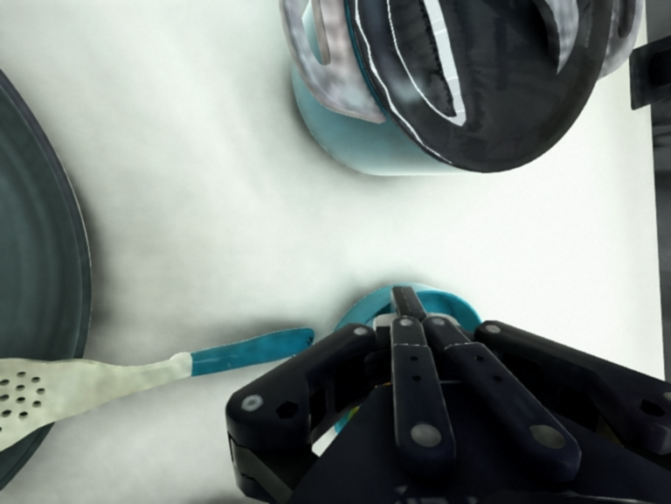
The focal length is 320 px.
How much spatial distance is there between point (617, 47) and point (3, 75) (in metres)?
0.23

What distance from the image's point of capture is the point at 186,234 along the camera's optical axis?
16.5 centimetres

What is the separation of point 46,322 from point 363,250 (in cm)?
15.9

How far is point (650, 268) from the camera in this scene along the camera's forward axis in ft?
1.01

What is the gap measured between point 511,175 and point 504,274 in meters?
0.07

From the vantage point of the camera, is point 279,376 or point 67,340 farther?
point 67,340

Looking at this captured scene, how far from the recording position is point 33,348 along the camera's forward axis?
14.3cm

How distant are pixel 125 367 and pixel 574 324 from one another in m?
0.33

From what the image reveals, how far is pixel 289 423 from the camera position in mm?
79

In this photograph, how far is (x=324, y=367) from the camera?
101mm

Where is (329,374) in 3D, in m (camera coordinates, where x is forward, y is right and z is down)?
(0.104, -0.002, 0.039)

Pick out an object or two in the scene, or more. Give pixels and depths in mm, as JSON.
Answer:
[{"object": "teal pot", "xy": [344, 109], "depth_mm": 101}, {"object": "slotted utensil", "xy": [72, 385], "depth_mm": 125}]

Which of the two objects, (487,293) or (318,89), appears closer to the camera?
(318,89)

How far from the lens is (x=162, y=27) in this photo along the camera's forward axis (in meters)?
0.15

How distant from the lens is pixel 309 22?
130mm

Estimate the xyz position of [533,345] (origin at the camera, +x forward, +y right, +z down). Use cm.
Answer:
(10.8, 6.6, 3.1)

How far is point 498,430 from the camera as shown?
76 mm

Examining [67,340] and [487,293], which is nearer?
[67,340]
